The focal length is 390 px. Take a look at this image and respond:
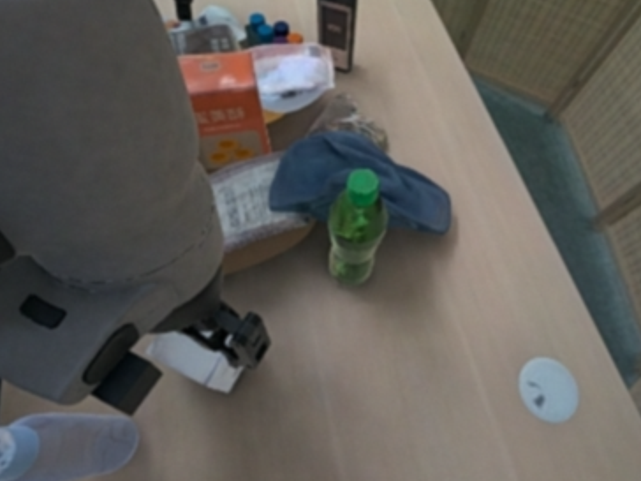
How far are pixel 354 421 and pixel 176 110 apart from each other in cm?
39.2

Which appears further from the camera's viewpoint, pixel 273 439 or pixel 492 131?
pixel 492 131

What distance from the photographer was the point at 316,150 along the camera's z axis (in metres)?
0.470

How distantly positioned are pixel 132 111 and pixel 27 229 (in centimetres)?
6.4

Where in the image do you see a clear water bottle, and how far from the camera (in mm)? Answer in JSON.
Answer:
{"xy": [103, 439], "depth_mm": 372}

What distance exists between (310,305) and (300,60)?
32.8 centimetres

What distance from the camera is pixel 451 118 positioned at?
0.616 meters

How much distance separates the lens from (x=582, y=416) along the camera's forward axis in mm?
430

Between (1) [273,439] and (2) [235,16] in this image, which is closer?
(1) [273,439]

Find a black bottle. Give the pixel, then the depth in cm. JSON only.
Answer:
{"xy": [337, 30], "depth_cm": 59.1}

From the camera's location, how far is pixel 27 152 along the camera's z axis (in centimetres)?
12.6

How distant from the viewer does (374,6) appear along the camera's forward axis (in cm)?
73.5

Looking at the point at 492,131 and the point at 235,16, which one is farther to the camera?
the point at 235,16

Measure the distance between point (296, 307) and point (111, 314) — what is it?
0.308m

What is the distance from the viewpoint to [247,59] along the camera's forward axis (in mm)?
447

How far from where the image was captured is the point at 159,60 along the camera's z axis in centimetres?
13.7

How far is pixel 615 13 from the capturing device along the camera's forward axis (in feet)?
3.599

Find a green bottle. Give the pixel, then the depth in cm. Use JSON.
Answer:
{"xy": [361, 226], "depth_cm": 35.7}

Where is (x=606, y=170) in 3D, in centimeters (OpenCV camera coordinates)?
(103.9, -25.7, 126.5)

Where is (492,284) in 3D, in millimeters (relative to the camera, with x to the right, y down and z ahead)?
(236, 57, 498)
